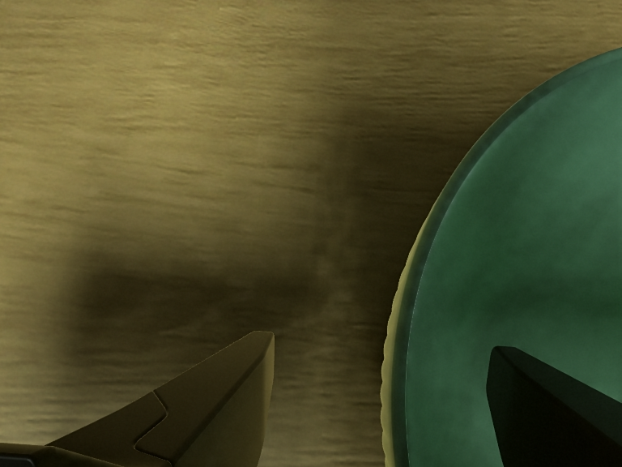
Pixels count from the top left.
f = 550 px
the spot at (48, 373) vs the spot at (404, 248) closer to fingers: spot at (404, 248)
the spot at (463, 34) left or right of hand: right
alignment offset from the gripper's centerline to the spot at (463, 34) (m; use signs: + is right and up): (0.03, 0.07)
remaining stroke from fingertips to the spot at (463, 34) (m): 0.10
